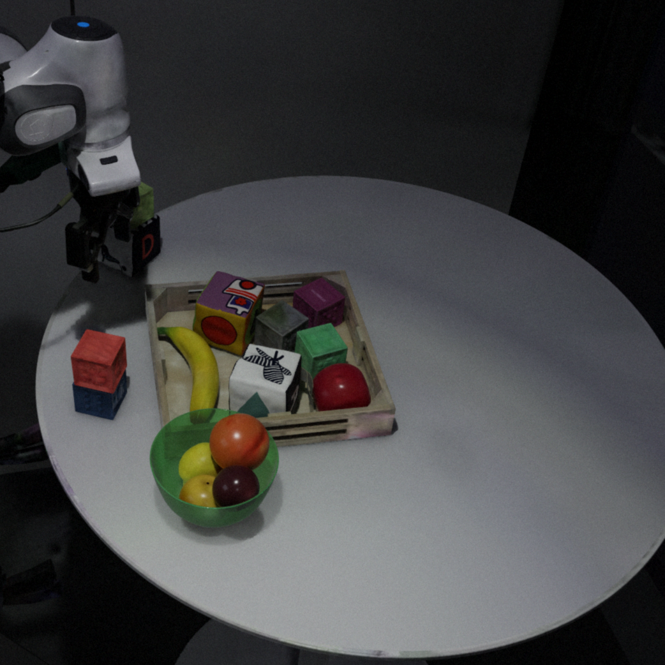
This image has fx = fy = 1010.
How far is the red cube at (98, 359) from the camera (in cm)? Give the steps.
Actual size ~ 7.4 cm
Endpoints: (92, 389), (105, 333)
Size in the image = sqrt((105 - 92)**2 + (389 - 333)**2) = 57 px
Distance = focal length * actual size / size in the image = 1010 * 7.4 / 57 = 131.1 cm
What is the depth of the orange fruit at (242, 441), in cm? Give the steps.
Actual size ~ 7.1 cm
Endpoints: (209, 439), (269, 443)
Size in the image = sqrt((269 - 209)**2 + (443 - 439)**2) = 60 px
Distance = focal length * actual size / size in the image = 1010 * 7.1 / 60 = 119.5 cm
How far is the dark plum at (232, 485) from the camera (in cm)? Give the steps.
Actual size ~ 5.4 cm
Endpoints: (212, 492), (257, 477)
Size in the image = sqrt((257 - 212)**2 + (492 - 477)**2) = 47 px
Distance = focal length * actual size / size in the image = 1010 * 5.4 / 47 = 116.0 cm
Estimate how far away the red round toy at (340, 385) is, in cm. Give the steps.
Actual size ~ 7.1 cm
Endpoints: (312, 389), (366, 383)
Size in the image = sqrt((366 - 312)**2 + (389 - 383)**2) = 54 px
Distance = focal length * actual size / size in the image = 1010 * 7.1 / 54 = 132.8 cm
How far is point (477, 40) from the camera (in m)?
2.067
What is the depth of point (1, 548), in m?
2.405
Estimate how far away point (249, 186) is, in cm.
176.1
